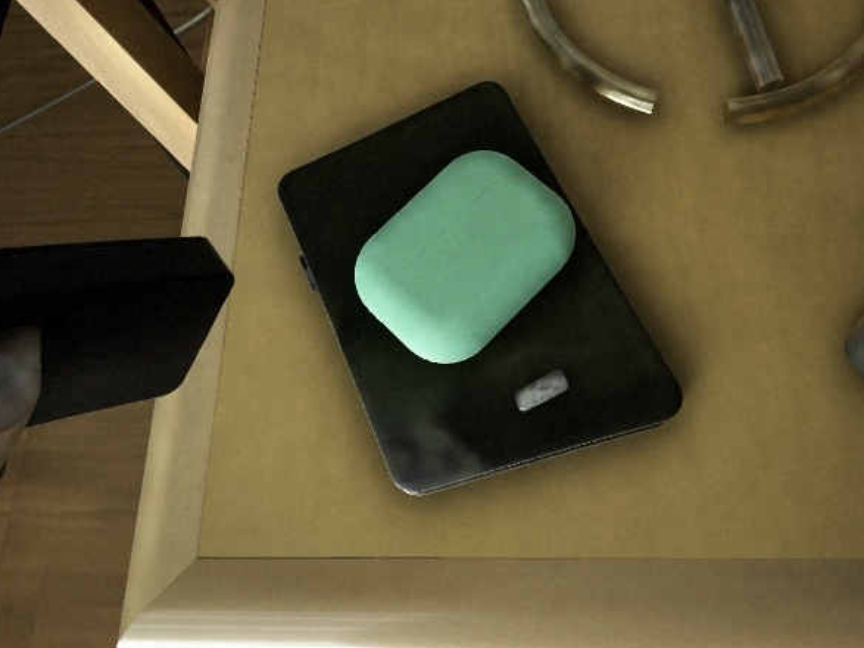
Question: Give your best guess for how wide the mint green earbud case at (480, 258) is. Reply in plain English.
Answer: Close to 0.058 m.

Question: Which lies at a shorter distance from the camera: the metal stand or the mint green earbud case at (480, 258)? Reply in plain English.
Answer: The nearer one is the mint green earbud case.

